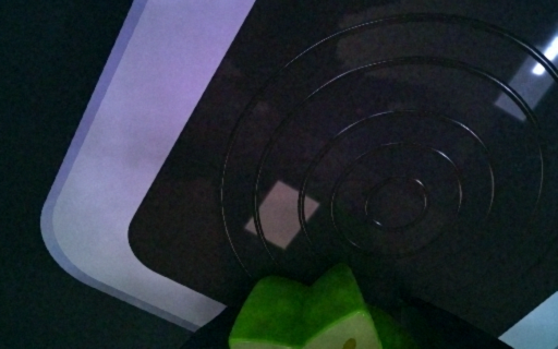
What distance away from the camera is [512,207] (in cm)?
10.1

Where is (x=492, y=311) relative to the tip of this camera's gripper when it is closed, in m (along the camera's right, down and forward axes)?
(0.050, 0.003, 0.004)

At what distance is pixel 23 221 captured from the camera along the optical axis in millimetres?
145

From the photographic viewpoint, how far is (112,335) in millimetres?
171

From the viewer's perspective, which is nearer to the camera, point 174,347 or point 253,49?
point 253,49

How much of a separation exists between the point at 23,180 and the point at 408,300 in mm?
132

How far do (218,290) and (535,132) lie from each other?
3.60 inches

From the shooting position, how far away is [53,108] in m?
0.126

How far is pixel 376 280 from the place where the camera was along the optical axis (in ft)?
0.368

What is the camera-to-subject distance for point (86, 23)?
11.5cm

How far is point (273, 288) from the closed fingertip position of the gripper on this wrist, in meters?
0.022

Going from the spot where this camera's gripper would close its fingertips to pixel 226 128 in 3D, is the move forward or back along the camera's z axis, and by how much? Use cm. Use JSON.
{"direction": "back", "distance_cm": 2.1}

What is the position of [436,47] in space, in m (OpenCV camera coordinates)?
(0.033, -0.027, 0.084)

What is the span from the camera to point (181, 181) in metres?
0.099

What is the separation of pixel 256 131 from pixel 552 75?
6.6 cm

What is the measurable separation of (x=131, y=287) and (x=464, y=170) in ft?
0.315

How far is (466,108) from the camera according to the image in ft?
0.295

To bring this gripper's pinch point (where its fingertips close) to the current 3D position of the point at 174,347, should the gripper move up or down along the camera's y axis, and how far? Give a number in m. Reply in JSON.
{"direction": "down", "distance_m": 0.039}

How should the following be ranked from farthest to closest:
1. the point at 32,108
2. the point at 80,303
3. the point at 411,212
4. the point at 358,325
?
the point at 80,303
the point at 32,108
the point at 411,212
the point at 358,325

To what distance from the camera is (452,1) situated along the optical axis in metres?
0.080

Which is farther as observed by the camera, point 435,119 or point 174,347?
point 174,347

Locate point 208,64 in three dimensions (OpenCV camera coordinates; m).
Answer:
(-0.015, -0.024, 0.086)

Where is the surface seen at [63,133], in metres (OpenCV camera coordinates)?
(-0.071, -0.013, 0.130)

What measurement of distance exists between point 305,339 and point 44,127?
10.7 centimetres

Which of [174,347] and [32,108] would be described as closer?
[32,108]

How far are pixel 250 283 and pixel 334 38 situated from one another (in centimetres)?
7.0

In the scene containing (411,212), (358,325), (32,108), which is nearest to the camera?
(358,325)
